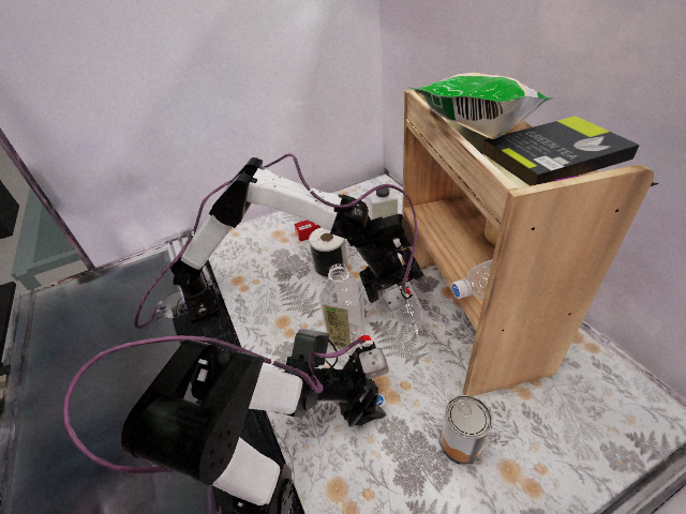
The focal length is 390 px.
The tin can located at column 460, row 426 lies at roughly 65.0 cm from the camera.
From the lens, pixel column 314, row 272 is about 111.0 cm away.
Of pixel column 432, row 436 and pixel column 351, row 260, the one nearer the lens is pixel column 432, row 436.
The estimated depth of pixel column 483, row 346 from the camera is 68.3 cm.
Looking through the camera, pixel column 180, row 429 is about 36.3 cm away.
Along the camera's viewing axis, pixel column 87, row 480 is 74.5 cm out.
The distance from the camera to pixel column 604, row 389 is 78.7 cm.
